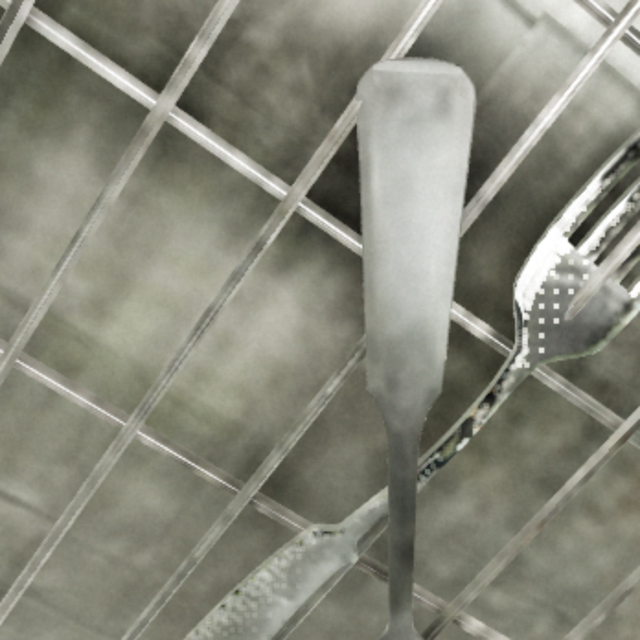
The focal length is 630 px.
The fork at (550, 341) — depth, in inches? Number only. 4.5
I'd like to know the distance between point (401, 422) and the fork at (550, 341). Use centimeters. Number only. 3.1
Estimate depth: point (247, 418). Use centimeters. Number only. 16.6
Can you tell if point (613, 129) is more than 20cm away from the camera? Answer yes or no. no
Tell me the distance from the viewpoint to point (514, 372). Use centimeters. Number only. 11.5
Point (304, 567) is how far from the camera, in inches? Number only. 5.8
